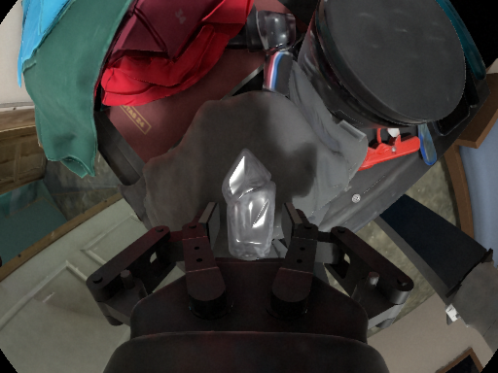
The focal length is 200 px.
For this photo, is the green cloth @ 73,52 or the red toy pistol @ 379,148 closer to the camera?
the green cloth
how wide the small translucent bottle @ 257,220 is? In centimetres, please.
3.5cm
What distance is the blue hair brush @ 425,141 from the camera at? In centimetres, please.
18.3cm
